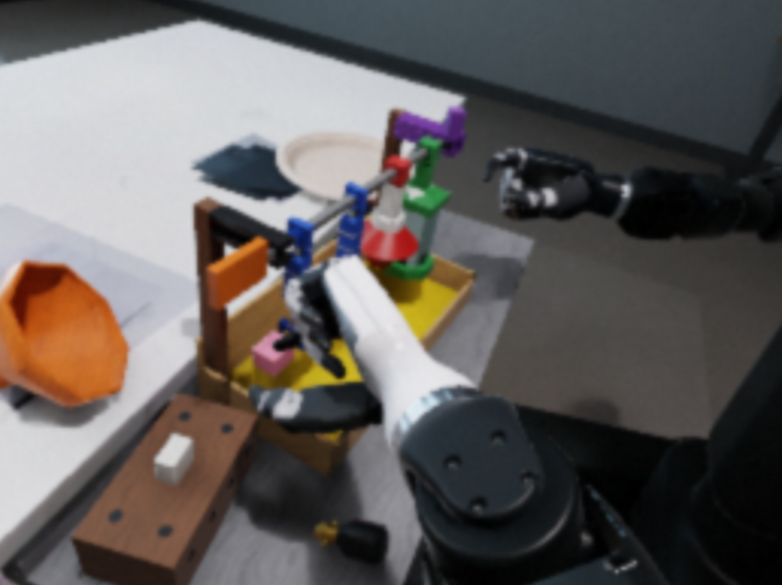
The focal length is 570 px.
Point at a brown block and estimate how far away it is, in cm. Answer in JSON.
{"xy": [153, 541], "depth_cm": 37.4}
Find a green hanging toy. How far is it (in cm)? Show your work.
Position in the image: (416, 201)
Edges: (421, 214), (441, 142)
Size in the image = √((441 − 421)² + (214 − 142)²) = 75 px
Real size ≈ 7.9 cm
Distance from the camera = focal length × real size ÷ size in the image = 570 × 7.9 ÷ 75 = 60.0 cm
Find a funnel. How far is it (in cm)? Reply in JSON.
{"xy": [43, 340], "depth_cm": 46.9}
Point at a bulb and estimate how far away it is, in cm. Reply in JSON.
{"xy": [347, 538], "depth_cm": 43.4}
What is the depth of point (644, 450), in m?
0.769
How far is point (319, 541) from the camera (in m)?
0.455
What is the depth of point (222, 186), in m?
0.756
